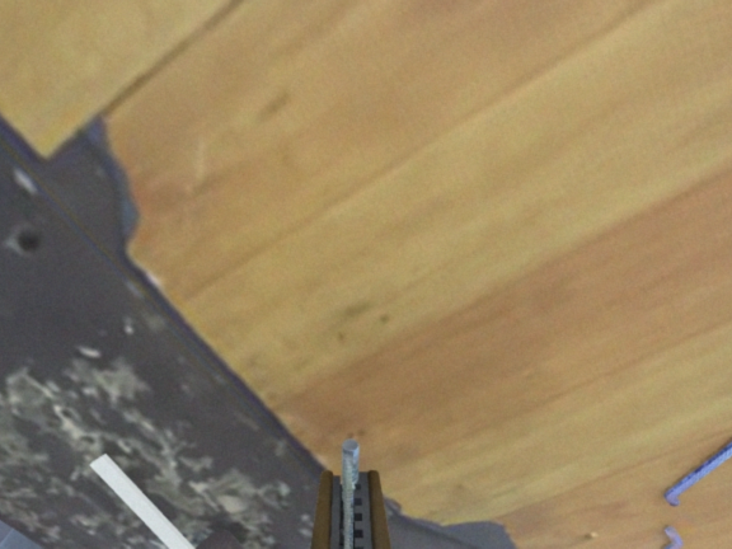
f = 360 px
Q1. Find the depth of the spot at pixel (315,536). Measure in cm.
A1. 8.5 centimeters

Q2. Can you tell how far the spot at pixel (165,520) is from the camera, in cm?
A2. 13.3 centimeters

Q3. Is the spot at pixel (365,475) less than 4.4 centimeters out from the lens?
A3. No

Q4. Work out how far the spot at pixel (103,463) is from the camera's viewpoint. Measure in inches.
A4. 4.9 inches

